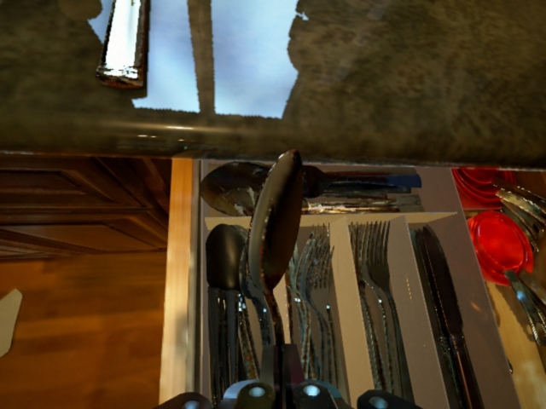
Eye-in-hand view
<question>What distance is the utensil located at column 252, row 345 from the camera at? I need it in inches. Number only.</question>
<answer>9</answer>
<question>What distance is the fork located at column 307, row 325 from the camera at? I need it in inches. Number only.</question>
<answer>9</answer>
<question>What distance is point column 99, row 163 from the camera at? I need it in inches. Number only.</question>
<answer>7</answer>
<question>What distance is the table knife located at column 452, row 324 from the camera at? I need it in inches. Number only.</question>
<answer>11</answer>
